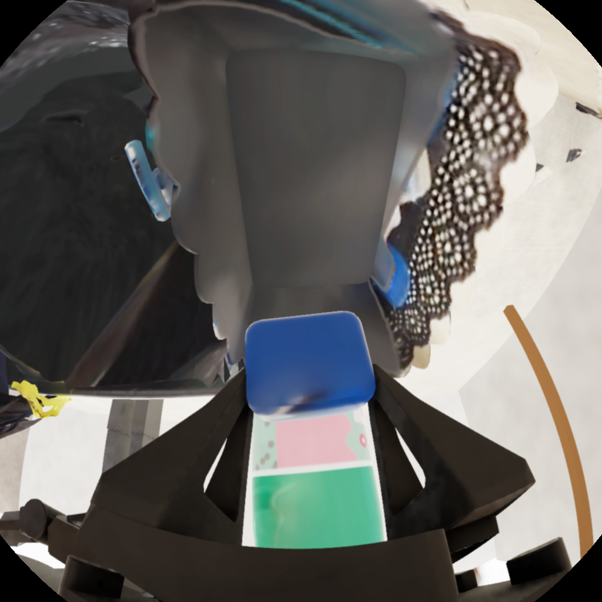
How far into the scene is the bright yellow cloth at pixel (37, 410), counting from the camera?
around 24.0 centimeters
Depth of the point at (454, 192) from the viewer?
around 9.2 centimeters
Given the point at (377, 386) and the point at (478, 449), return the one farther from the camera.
the point at (377, 386)
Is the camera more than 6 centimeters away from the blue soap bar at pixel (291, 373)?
yes
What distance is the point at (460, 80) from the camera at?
around 6.3 centimeters
